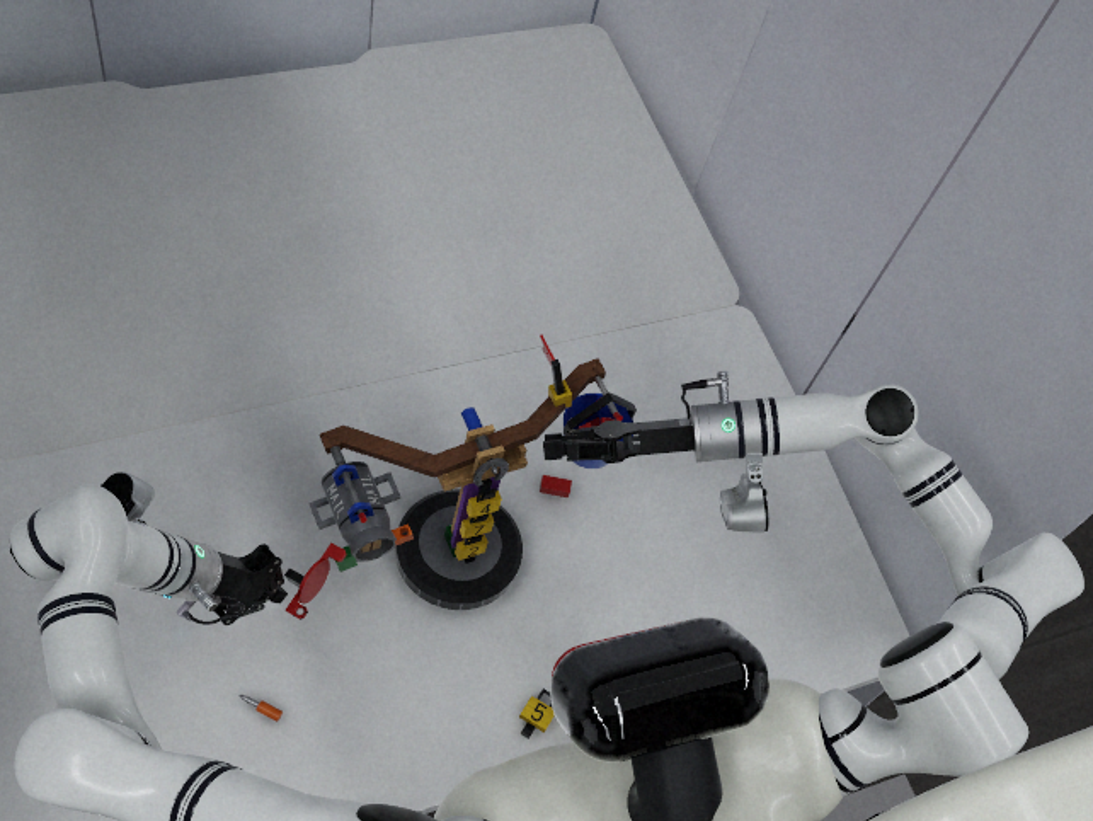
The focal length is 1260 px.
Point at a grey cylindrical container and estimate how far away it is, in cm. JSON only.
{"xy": [365, 493], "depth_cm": 137.8}
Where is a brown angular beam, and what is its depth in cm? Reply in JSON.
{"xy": [581, 382], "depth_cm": 140.8}
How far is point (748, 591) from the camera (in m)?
1.665
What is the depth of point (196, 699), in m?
1.458
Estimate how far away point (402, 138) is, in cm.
192.5
